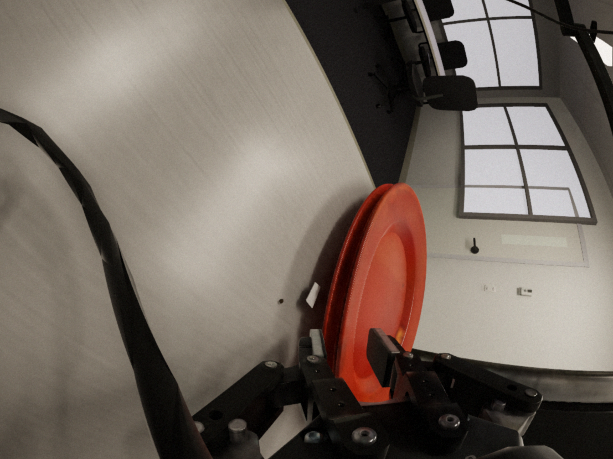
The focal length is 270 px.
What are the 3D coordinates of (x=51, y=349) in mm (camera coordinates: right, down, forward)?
(-92, 44, 59)

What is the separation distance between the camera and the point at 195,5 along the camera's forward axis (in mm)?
97

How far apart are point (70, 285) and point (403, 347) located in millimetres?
358

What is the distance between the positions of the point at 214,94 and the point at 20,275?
0.115 meters

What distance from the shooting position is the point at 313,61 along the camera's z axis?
18.0 centimetres

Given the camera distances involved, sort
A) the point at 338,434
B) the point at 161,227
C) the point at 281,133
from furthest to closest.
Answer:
the point at 281,133 > the point at 161,227 > the point at 338,434

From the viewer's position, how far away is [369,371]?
0.833 feet

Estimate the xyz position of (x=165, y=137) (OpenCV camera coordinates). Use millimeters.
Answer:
(-59, -39, 99)

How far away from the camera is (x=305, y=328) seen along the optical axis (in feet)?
0.609

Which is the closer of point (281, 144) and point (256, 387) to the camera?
point (256, 387)

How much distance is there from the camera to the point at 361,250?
17.3cm

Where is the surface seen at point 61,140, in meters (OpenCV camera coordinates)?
(-0.086, -0.031, 0.063)

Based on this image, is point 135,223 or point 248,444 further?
point 135,223

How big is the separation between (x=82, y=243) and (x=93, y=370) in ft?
0.166

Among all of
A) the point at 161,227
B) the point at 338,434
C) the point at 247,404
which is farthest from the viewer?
the point at 161,227

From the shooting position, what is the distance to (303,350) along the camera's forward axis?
131mm

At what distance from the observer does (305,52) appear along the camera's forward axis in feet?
0.567

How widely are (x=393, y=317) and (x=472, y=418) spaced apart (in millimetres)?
248

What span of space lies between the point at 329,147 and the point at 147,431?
0.712 feet

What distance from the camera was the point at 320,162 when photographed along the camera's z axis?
0.632ft

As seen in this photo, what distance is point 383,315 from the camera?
0.269 m

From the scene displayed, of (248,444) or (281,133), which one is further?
(281,133)

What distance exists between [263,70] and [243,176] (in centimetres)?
6.8
